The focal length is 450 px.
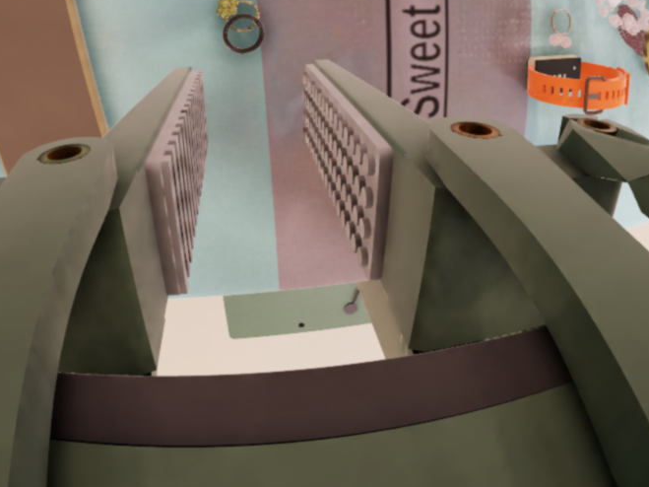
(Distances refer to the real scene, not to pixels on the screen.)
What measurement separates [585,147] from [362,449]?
4.6 centimetres

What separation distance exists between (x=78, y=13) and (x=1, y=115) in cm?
7.7

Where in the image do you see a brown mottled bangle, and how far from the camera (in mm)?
[646,54], 267 mm

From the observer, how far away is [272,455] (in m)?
0.02

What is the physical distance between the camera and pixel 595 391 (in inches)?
0.83

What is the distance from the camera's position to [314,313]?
89.8cm

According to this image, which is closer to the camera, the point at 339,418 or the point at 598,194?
the point at 339,418

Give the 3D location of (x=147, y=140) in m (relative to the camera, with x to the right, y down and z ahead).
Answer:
(-0.025, -0.014, 0.059)

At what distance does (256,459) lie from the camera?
0.02 m

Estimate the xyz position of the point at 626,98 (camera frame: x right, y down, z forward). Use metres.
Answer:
(0.189, -0.077, 0.228)

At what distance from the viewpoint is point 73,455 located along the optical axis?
0.02 metres

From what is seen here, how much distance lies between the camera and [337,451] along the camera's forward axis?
0.84 inches

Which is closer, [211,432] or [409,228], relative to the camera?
[211,432]

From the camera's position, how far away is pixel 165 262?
0.203 ft

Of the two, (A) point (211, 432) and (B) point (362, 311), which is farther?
(B) point (362, 311)

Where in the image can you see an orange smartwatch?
[543, 76]

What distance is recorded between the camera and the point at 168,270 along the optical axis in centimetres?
6.3
